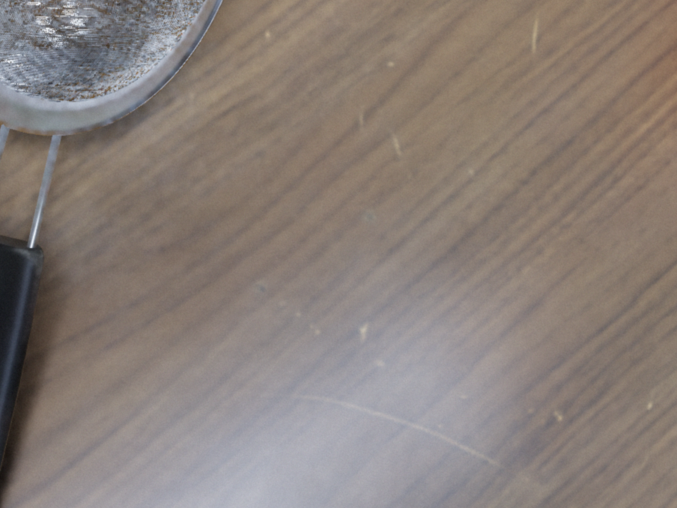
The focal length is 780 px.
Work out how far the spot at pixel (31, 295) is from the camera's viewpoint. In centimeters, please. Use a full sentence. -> The distance between the camera and the spot at pixel (31, 295) comes out to 22.2 cm.
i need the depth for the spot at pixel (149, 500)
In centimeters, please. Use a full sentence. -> The distance between the lens and the spot at pixel (149, 500) is 24.4 cm.
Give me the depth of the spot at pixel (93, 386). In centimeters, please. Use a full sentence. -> The range from the camera to the spot at pixel (93, 386) is 24.8 cm.
